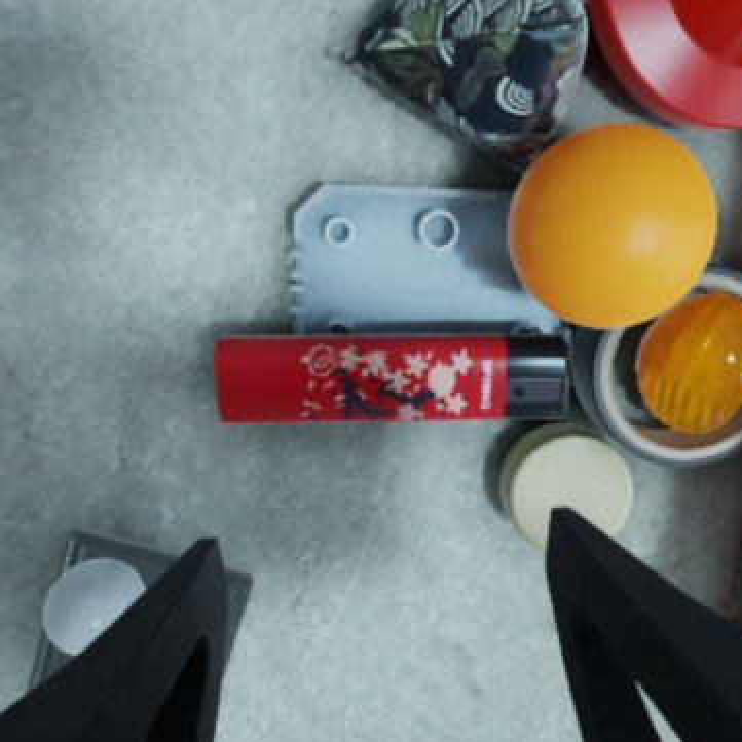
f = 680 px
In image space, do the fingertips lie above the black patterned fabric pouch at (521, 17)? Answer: No.
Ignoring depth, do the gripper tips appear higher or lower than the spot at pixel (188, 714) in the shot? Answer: In the shot, the gripper tips appear higher than the spot at pixel (188, 714).
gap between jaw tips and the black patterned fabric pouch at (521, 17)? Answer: The black patterned fabric pouch at (521, 17) lies roughly 10 centimetres from the fingertips.
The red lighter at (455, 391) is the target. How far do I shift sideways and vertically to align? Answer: Before approaching the red lighter at (455, 391), the arm must first move 2 centimetres right and 0 centimetres up.
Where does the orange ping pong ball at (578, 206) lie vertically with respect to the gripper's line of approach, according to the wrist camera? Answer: In the eye-in-hand camera, the up/down gap between the gripper's aim and the orange ping pong ball at (578, 206) is 5 centimetres up.
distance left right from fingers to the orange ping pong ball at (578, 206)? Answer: Lining my fingers up with the orange ping pong ball at (578, 206) takes a sideways move of 4 centimetres right.
